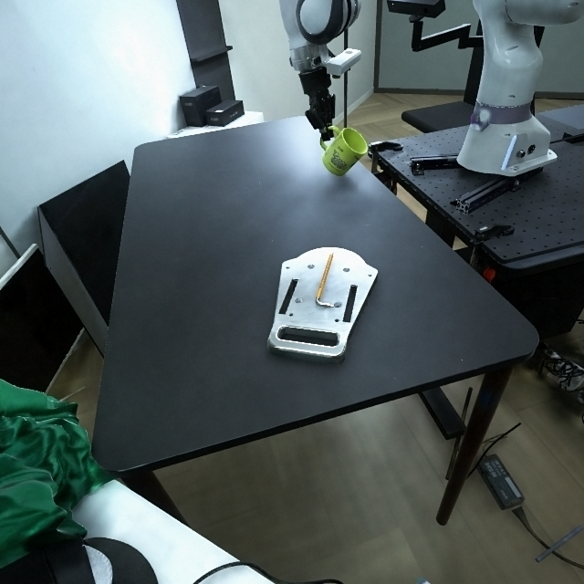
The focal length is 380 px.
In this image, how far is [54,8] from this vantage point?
51.87 inches

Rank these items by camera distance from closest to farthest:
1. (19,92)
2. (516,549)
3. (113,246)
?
(516,549)
(19,92)
(113,246)

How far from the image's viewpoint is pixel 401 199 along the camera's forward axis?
2492mm

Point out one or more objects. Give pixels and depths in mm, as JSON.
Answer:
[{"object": "silver metal plate", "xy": [309, 272], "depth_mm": 739}, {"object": "lime-green mug", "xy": [347, 151], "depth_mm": 994}, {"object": "black box", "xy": [193, 111], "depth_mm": 1887}]

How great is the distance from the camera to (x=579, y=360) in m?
1.451

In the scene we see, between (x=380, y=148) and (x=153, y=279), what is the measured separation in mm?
759

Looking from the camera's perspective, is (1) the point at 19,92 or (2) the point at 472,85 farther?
(2) the point at 472,85

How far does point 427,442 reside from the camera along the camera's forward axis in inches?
49.79

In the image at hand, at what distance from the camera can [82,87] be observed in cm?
146.6

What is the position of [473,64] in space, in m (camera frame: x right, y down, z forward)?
(1.094, -1.375, 2.306)

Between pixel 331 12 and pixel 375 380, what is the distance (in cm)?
69.4

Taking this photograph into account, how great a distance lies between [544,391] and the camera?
4.491ft

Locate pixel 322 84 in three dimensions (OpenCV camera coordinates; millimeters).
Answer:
(74, -506, 930)

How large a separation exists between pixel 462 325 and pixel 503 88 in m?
0.523

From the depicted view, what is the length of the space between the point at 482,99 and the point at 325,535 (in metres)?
1.184

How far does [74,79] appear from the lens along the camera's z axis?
1.433 m

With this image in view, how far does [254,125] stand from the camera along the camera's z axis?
150.2 centimetres

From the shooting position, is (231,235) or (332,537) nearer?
(231,235)
